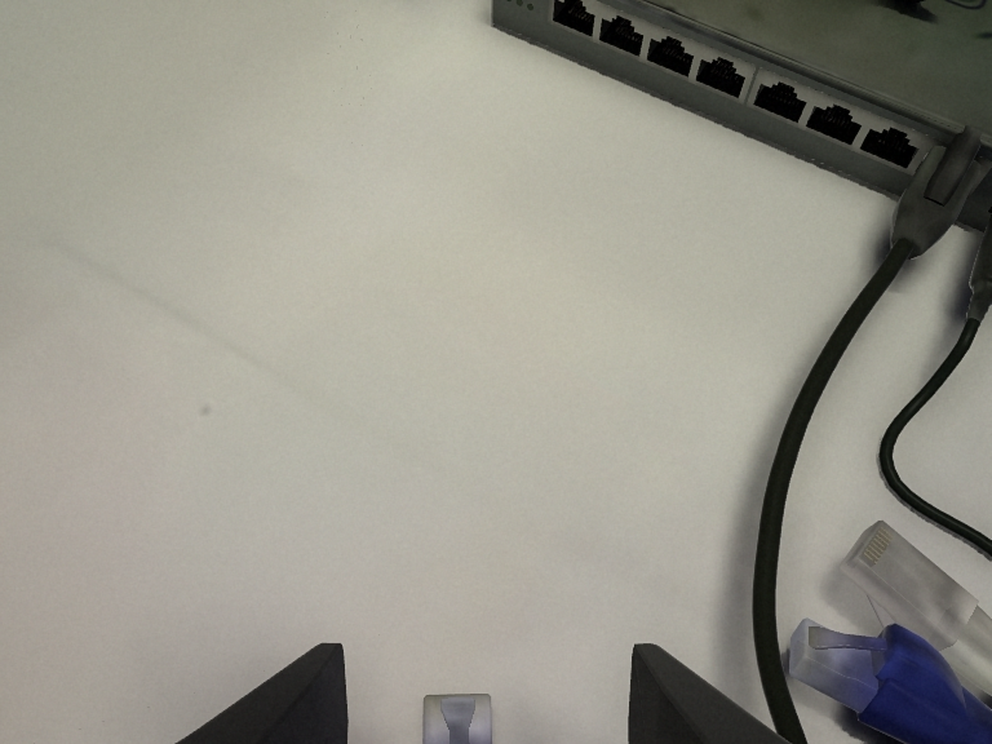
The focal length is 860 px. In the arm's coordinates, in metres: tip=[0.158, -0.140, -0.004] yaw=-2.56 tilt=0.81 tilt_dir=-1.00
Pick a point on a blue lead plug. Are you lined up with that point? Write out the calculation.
Blue lead plug: pixel (909, 709)
Spot straight below the gripper: (487, 729)
Error right in the picture ≈ 0.071 m
Error up in the picture ≈ 0.002 m
Picture right, in the arm's axes = (cos(yaw), sin(yaw)) = (cos(-2.56), sin(-2.56)) = (-0.836, -0.549)
Picture up, in the arm's axes = (-sin(yaw), cos(yaw)) = (0.549, -0.836)
Move = error right × picture right + error up × picture up = 0.071 × (-0.836, -0.549) + 0.002 × (0.549, -0.836) = (-0.058, -0.041) m
Target = tip + move = (0.158, -0.140) + (-0.058, -0.041) = (0.100, -0.181) m
Length of the move = √((-0.058)² + (-0.041)²) = 0.071 m
Lined up (within 0.02 m)? 0.071 ≥ 0.02, so no
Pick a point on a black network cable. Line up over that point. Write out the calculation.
Black network cable: pixel (767, 579)
Spot straight below the gripper: (487, 729)
Error right in the picture ≈ 0.049 m
Error up in the picture ≈ 0.023 m
Picture right, in the arm's axes = (cos(yaw), sin(yaw)) = (cos(-2.56), sin(-2.56)) = (-0.836, -0.549)
Picture up, in the arm's axes = (-sin(yaw), cos(yaw)) = (0.549, -0.836)
Move = error right × picture right + error up × picture up = 0.049 × (-0.836, -0.549) + 0.023 × (0.549, -0.836) = (-0.028, -0.046) m
Target = tip + move = (0.158, -0.140) + (-0.028, -0.046) = (0.130, -0.186) m
Length of the move = √((-0.028)² + (-0.046)²) = 0.054 m
Lined up already (within 0.02 m)? 0.054 ≥ 0.02, so no
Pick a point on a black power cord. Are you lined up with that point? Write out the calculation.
Black power cord: pixel (902, 491)
Spot straight below the gripper: (487, 729)
Error right in the picture ≈ 0.085 m
Error up in the picture ≈ 0.046 m
Picture right, in the arm's axes = (cos(yaw), sin(yaw)) = (cos(-2.56), sin(-2.56)) = (-0.836, -0.549)
Picture up, in the arm's axes = (-sin(yaw), cos(yaw)) = (0.549, -0.836)
Move = error right × picture right + error up × picture up = 0.085 × (-0.836, -0.549) + 0.046 × (0.549, -0.836) = (-0.046, -0.085) m
Target = tip + move = (0.158, -0.140) + (-0.046, -0.085) = (0.112, -0.225) m
Length of the move = √((-0.046)² + (-0.085)²) = 0.097 m
Lined up (within 0.02 m)? 0.097 ≥ 0.02, so no
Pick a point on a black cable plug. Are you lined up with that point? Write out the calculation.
Black cable plug: pixel (942, 167)
Spot straight below the gripper: (487, 729)
Error right in the picture ≈ 0.100 m
Error up in the picture ≈ 0.114 m
Picture right, in the arm's axes = (cos(yaw), sin(yaw)) = (cos(-2.56), sin(-2.56)) = (-0.836, -0.549)
Picture up, in the arm's axes = (-sin(yaw), cos(yaw)) = (0.549, -0.836)
Move = error right × picture right + error up × picture up = 0.100 × (-0.836, -0.549) + 0.114 × (0.549, -0.836) = (-0.021, -0.150) m
Target = tip + move = (0.158, -0.140) + (-0.021, -0.150) = (0.137, -0.290) m
Length of the move = √((-0.021)² + (-0.150)²) = 0.151 m
Lined up (within 0.02 m)? 0.151 ≥ 0.02, so no
